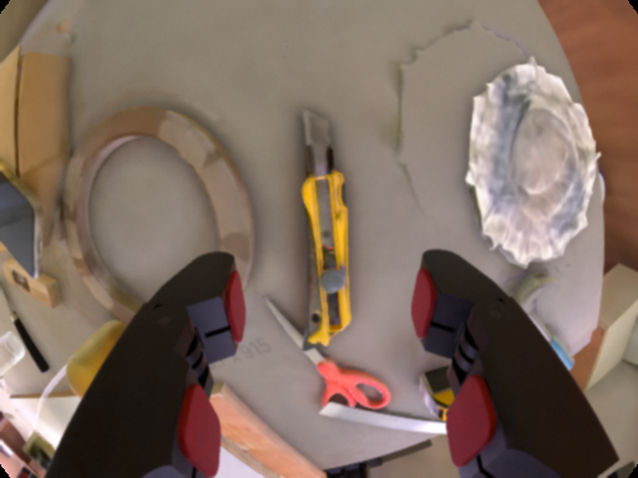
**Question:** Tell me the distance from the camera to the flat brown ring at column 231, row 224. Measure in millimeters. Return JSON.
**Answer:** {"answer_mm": 187}

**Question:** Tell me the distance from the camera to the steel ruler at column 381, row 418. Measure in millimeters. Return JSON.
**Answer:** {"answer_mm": 272}

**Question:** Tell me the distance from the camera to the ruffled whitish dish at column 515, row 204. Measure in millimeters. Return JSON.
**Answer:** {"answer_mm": 192}

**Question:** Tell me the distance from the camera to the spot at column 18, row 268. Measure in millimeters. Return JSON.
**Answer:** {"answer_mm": 209}

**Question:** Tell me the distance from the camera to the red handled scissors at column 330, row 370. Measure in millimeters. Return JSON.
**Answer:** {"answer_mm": 243}

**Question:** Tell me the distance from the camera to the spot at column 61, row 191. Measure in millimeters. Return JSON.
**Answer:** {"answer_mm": 178}

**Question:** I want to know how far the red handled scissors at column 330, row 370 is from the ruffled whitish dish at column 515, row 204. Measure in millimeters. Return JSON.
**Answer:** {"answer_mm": 232}

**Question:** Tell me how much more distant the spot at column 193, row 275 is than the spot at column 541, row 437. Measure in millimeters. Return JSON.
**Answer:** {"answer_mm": 86}

